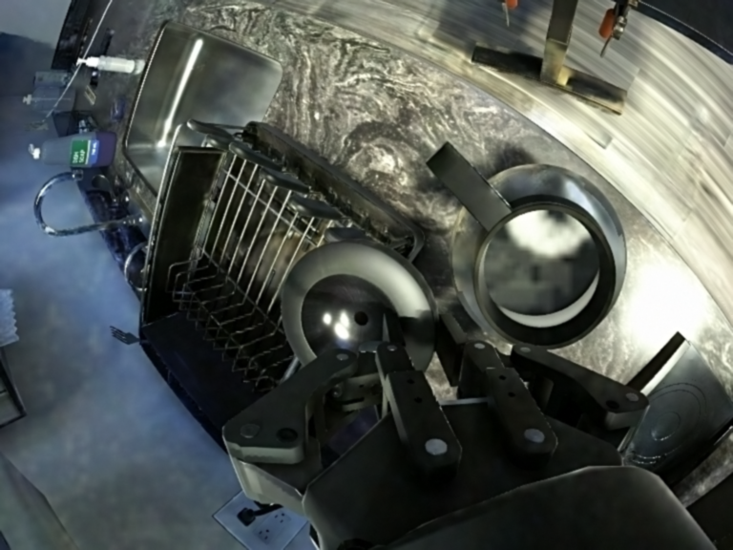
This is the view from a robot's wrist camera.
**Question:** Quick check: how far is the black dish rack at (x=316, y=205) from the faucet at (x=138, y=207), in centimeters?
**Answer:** 63 cm

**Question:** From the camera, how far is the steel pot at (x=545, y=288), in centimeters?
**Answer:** 32 cm

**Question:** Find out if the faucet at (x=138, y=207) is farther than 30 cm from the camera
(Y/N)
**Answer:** Y

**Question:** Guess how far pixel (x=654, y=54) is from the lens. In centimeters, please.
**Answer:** 68 cm

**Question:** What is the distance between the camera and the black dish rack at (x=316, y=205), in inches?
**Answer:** 11 in

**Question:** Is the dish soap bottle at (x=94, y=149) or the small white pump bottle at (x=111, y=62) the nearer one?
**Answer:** the small white pump bottle

